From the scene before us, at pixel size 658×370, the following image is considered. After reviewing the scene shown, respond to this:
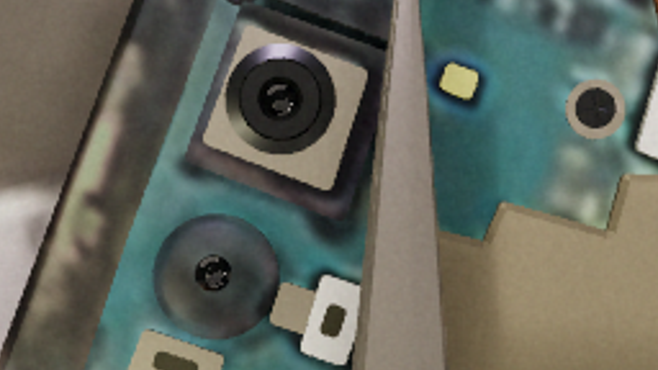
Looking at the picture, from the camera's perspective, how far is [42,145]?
0.375 ft

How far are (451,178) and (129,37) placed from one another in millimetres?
26

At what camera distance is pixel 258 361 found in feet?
0.357

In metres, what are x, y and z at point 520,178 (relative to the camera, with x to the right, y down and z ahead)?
(0.014, 0.000, 0.109)

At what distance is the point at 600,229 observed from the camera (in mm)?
108

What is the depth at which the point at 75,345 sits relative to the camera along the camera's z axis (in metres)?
0.109

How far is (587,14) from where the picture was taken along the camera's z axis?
0.356 ft

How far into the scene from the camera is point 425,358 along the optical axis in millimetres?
99

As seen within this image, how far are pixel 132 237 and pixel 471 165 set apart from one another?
25 mm

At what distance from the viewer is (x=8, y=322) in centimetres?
11.4

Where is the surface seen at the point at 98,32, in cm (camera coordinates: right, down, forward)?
(-1.8, -1.2, 11.4)

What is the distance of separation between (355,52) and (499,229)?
1.7 cm

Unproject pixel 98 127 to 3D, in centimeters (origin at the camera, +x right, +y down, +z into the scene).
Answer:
(-1.7, -0.4, 10.9)

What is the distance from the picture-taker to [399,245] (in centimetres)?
9.9

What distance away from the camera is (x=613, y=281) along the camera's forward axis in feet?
0.352

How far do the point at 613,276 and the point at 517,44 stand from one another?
1.8 cm
